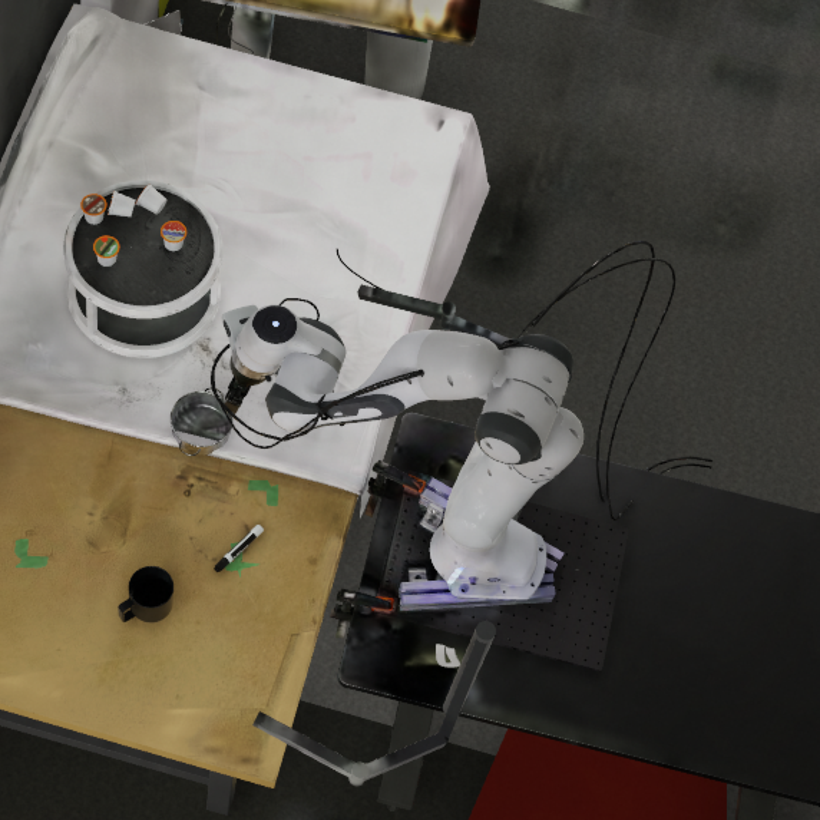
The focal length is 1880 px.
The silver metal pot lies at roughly 370 centimetres from the camera.
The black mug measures 8 centimetres across.
